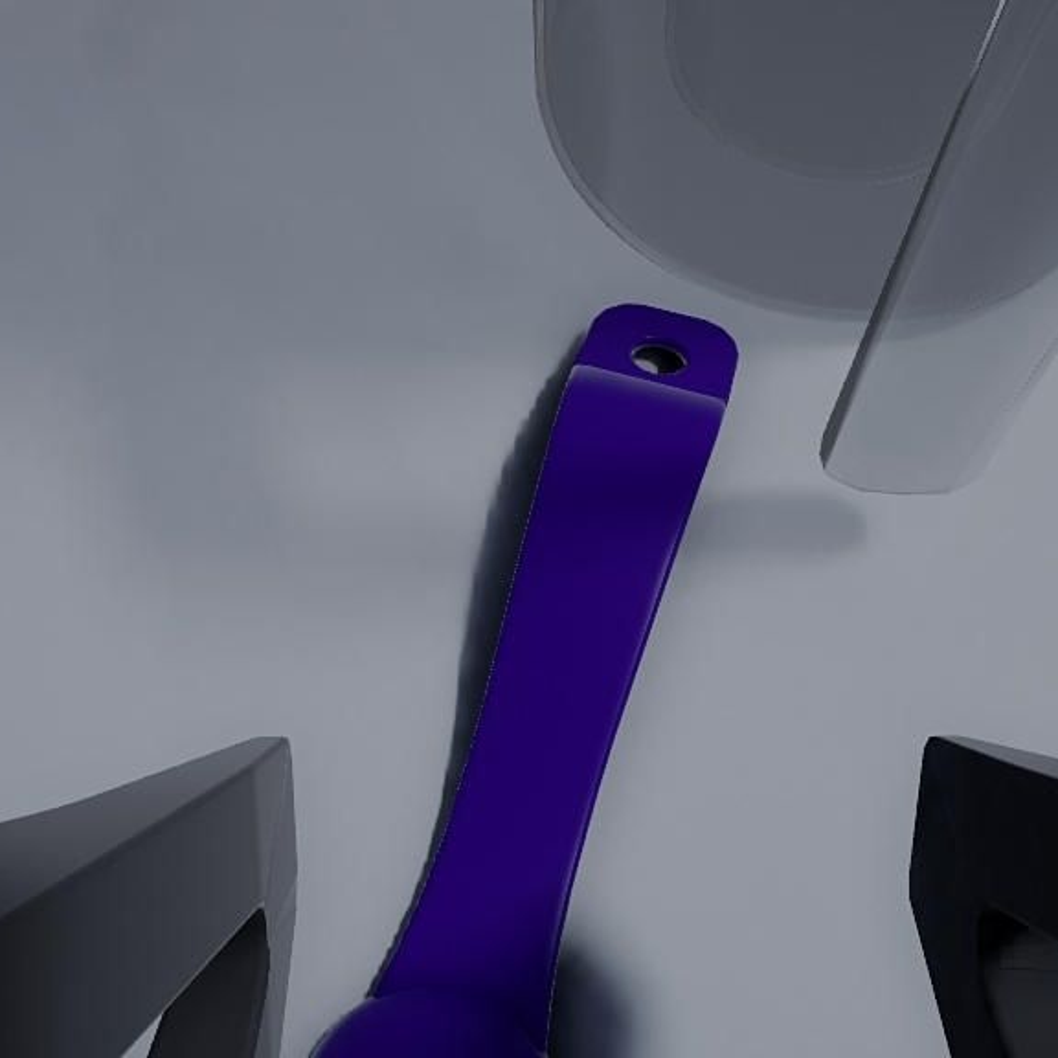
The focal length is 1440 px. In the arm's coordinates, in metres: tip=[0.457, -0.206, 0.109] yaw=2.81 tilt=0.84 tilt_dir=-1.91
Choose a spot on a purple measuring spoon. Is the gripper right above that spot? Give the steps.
Purple measuring spoon: pixel (487, 972)
Going straight down, the gripper lands at: (576, 923)
Gap right in the image ≈ -0.008 m
Gap up in the image ≈ -0.006 m
Image right, in the arm's axes = (cos(yaw), sin(yaw)) = (cos(2.81), sin(2.81)) = (-0.946, 0.326)
Image up, in the arm's axes = (-sin(yaw), cos(yaw)) = (-0.326, -0.946)
Move = gap right × image right + gap up × image up = -0.008 × (-0.946, 0.326) + (-0.006) × (-0.326, -0.946) = (0.010, 0.003) m
Target = tip + move = (0.457, -0.206) + (0.010, 0.003) = (0.467, -0.203) m
Distance to move = √(0.010² + 0.003²) = 0.010 m
Lined up (within 0.02 m)? 0.010 < 0.02, so yes
